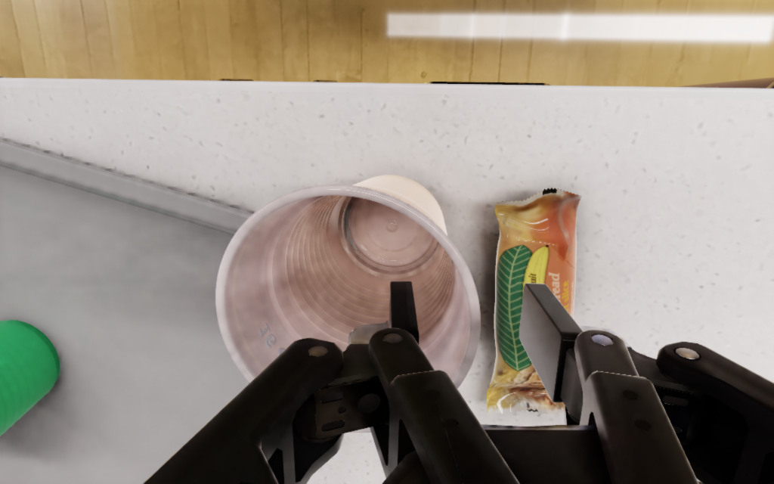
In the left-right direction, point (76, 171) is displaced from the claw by 7.8 inches to the left.
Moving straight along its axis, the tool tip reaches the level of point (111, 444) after 5.5 inches.
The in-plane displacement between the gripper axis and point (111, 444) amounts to 8.7 inches to the left and 6.8 inches down.
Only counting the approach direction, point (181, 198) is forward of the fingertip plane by 4.5 inches.
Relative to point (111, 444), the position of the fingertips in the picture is higher.
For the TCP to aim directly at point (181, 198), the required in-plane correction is 5.4 inches to the left and 0.4 inches up.
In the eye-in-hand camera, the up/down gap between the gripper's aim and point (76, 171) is 1.0 inches up.
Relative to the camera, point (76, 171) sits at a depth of 11.1 inches.
